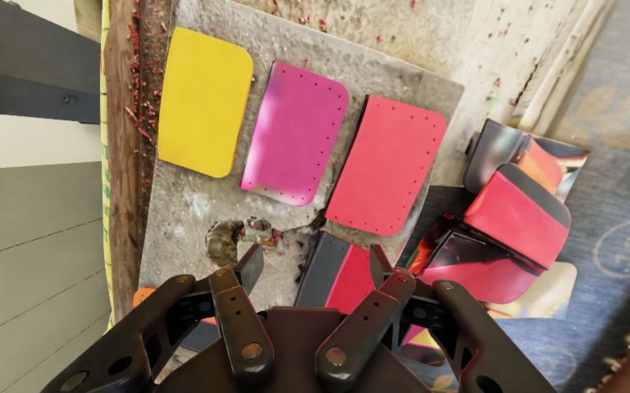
What's the additional depth of the point at (601, 226) compared with the red black leather panel at pixel (544, 227)? Roughly 2.9 centimeters.
What depth would a depth sensor at the camera report for the magenta leather panel at pixel (289, 175)? 18.8 centimeters, roughly.
From the camera, how far is the point at (542, 282)? 23.3 centimeters or so.
Can you tell how far the point at (37, 238) is from the camera? Around 82.7 centimeters.
